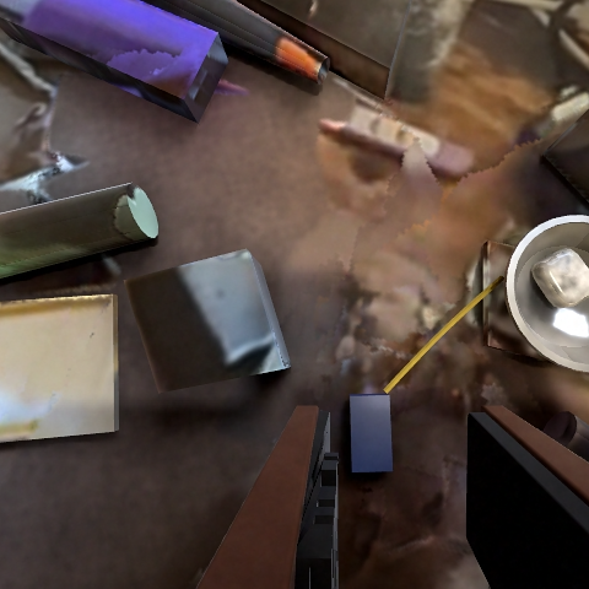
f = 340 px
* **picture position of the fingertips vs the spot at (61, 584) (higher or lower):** higher
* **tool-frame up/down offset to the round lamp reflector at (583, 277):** up 3.8 centimeters
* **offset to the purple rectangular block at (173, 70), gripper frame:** left 5.8 centimeters, then up 9.6 centimeters, then forward 3.2 centimeters
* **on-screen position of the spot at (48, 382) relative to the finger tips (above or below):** above
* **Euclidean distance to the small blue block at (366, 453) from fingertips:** 1.9 centimeters
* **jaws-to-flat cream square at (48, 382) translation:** left 8.7 centimeters, then up 1.2 centimeters, then forward 2.2 centimeters
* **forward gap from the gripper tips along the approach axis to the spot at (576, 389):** 2.5 centimeters
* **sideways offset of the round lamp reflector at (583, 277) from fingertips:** right 4.9 centimeters
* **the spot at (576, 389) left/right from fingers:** right 5.2 centimeters
